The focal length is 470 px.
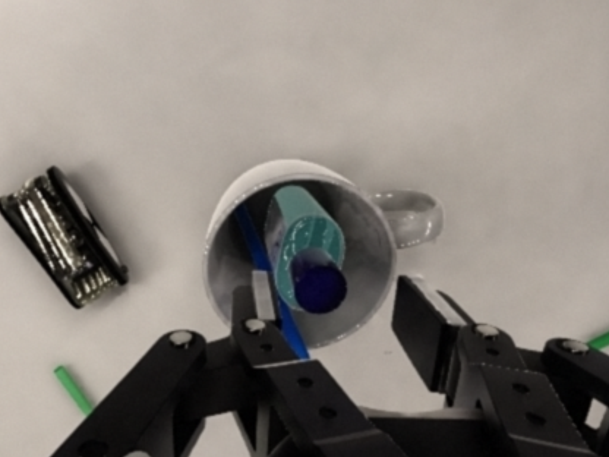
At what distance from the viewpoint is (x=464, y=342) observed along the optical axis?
12.1 cm

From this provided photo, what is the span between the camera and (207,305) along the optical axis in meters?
0.326

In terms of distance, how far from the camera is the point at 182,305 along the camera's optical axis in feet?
1.061

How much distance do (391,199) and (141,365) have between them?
223 millimetres

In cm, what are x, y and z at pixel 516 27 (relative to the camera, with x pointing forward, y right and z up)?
(31.0, 11.9, 11.6)

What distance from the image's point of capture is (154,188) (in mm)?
299

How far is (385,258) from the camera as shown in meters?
0.238

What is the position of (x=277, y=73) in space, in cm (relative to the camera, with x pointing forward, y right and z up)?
(29.3, -2.0, 9.3)

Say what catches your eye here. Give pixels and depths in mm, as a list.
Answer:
- teal bottle [308,220]: 224 mm

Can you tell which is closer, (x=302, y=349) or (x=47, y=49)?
(x=302, y=349)

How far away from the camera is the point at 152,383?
3.63 inches

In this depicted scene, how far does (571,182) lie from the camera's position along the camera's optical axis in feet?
1.126

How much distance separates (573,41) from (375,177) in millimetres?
135

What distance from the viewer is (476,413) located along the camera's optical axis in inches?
3.82

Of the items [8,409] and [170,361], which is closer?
[170,361]

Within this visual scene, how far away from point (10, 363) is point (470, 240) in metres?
0.345

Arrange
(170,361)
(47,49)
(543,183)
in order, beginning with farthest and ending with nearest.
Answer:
(543,183) → (47,49) → (170,361)
